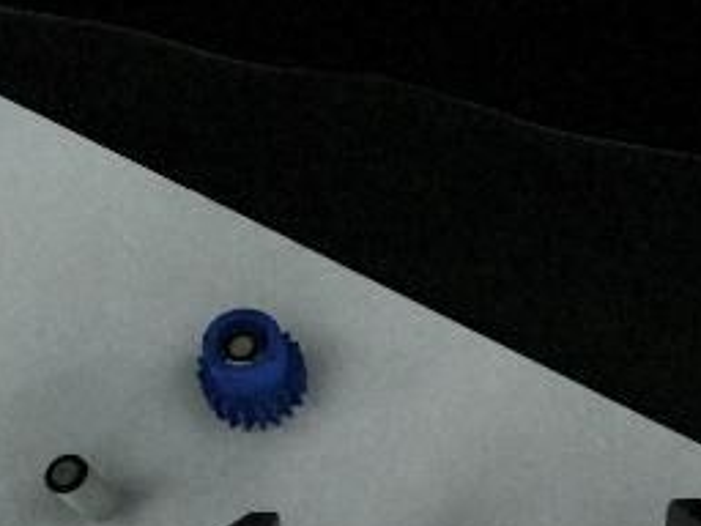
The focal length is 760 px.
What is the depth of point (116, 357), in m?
0.173
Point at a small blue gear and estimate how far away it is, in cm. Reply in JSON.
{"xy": [272, 371], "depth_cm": 15.2}
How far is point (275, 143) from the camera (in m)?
0.208
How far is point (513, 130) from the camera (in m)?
0.213
